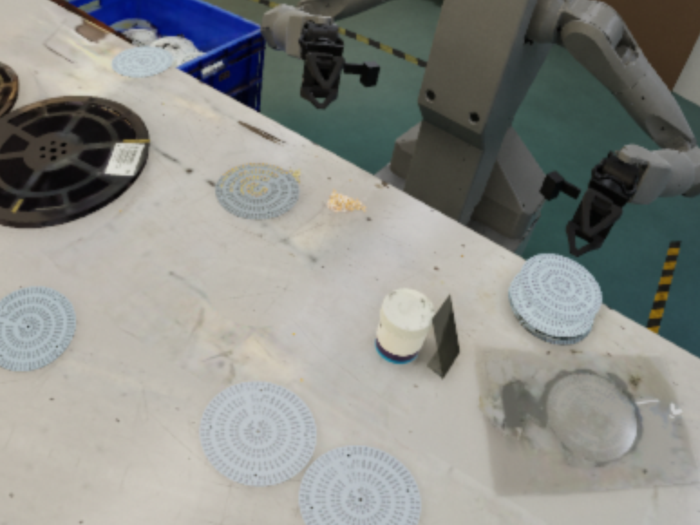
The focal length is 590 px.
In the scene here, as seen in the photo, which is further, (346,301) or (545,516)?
(346,301)

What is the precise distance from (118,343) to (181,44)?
1326 mm

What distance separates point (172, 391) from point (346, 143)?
1823 mm

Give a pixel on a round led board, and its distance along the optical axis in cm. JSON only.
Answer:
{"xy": [275, 190], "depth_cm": 89.0}

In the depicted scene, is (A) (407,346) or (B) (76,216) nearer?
(A) (407,346)

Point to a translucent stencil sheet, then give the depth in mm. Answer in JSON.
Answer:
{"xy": [554, 395], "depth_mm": 703}

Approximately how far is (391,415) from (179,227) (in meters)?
0.394

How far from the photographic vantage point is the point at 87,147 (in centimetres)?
88.8

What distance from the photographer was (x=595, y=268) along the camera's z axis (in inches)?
80.82

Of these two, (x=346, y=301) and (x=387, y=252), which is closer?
(x=346, y=301)

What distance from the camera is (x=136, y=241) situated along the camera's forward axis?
788 mm

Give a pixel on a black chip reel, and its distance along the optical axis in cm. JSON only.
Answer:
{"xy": [42, 187], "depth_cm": 81.8}

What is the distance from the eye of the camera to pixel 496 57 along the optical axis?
1183mm

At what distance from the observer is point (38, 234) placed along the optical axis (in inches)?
30.27

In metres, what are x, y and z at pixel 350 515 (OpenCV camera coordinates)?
(-0.006, 0.259, 0.574)

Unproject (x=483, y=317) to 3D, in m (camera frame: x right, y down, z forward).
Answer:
(0.179, 0.075, 0.780)

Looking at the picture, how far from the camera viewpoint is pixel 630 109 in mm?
1197

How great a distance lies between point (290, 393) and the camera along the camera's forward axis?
66.4 cm

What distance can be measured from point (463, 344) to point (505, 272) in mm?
157

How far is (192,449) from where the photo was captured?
0.602 metres
